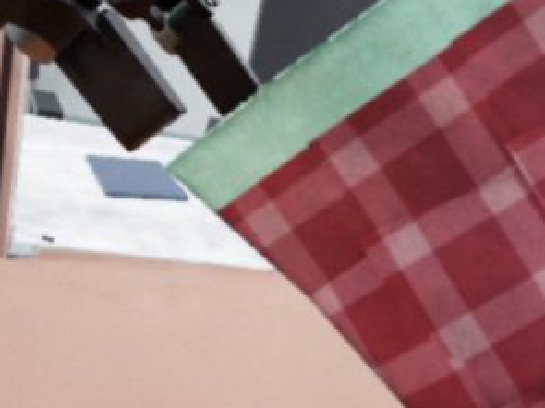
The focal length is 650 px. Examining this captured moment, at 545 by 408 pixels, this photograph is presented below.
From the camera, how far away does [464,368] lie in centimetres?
23.7

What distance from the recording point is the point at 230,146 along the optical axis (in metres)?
0.255

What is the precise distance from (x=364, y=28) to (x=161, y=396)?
0.488 m

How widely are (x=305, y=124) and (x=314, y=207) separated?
3.3 cm

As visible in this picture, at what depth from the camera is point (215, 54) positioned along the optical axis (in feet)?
0.936

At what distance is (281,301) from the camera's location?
0.875 meters

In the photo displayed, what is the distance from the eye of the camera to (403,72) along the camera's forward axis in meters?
0.235

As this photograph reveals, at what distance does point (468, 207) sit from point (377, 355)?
67 millimetres

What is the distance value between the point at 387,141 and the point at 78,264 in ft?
2.240

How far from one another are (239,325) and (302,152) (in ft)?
1.872

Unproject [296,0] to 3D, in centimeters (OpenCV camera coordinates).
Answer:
(5.0, -41.7, 131.9)

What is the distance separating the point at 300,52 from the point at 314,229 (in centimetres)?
115.3

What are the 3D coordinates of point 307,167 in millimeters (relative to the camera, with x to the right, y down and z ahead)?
(14, -14, 248)

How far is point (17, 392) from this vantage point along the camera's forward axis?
0.595 meters

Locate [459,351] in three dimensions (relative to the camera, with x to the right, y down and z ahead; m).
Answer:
(0.070, 0.055, 0.238)

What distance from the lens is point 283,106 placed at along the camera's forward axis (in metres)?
0.245

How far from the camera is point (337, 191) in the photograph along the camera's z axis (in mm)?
247

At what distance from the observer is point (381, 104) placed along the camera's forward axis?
0.782 ft
